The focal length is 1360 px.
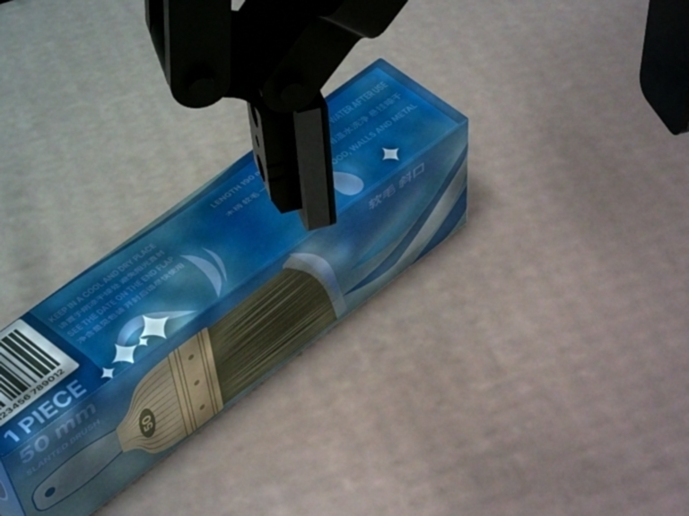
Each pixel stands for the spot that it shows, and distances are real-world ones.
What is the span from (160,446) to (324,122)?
0.198 metres

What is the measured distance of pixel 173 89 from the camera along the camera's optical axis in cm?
26.5

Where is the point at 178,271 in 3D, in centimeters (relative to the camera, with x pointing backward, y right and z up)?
(-44.0, -5.4, -0.4)

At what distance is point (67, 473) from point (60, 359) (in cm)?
3.6

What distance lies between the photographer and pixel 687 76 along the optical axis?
310mm

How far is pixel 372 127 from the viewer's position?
1.579ft

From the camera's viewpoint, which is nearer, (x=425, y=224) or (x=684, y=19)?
(x=684, y=19)

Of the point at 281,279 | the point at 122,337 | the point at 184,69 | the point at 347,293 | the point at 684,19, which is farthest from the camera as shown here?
the point at 347,293

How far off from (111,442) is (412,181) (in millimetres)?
137

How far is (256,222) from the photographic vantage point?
45.3cm

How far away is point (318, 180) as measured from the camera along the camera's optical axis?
296 mm

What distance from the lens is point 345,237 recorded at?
46.5cm

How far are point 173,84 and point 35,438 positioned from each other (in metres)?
0.172

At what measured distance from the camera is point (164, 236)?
1.481ft

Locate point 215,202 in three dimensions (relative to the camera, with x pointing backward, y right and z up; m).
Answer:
(-0.461, -0.043, 0.019)

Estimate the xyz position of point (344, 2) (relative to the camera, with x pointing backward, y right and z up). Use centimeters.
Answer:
(-25.7, 0.0, 4.8)

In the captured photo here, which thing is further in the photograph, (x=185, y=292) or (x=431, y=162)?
(x=431, y=162)

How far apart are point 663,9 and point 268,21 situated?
0.312 ft

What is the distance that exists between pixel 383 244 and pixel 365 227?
0.017m

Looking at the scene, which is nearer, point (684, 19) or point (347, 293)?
point (684, 19)

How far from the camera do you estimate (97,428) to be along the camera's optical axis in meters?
0.421

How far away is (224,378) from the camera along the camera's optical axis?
458 millimetres

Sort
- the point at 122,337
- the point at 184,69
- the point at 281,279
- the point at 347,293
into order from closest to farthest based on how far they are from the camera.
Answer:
the point at 184,69 < the point at 122,337 < the point at 281,279 < the point at 347,293
